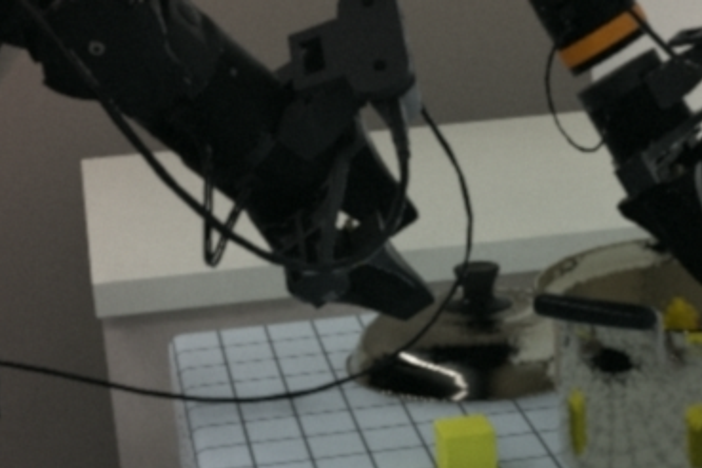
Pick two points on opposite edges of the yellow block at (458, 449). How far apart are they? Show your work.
Actual size: about 4.1 cm
Edges: (435, 451), (496, 447)
Size in the image = sqrt((496 - 435)^2 + (451 - 447)^2) = 61 px
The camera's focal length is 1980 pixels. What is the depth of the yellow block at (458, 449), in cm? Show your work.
Depth = focal length * actual size / size in the image = 1980 * 4.1 / 61 = 133.1 cm
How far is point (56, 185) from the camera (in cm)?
226.1
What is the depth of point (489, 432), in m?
1.275
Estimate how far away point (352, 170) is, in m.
0.975
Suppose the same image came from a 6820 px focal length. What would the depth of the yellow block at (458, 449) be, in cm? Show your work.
Depth = focal length * actual size / size in the image = 6820 * 4.1 / 61 = 458.4 cm
